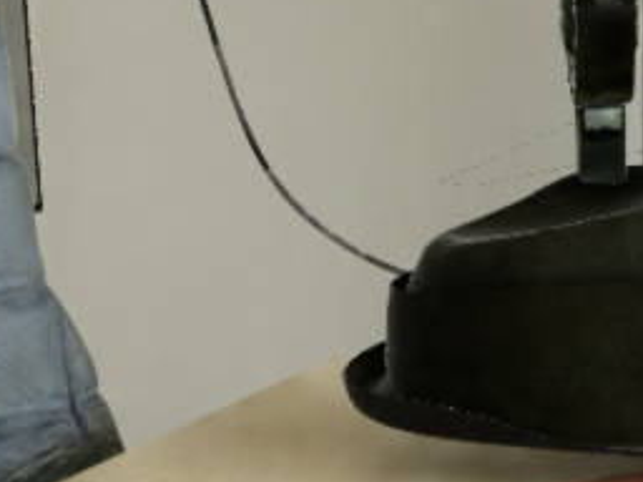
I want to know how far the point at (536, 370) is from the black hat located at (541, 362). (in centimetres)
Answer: 0.4
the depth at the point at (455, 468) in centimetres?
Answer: 107.0
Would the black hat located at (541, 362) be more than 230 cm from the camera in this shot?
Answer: no
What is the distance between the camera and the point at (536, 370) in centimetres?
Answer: 103.1
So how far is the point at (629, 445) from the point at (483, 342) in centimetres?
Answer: 7.8
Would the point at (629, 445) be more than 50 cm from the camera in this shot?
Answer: yes
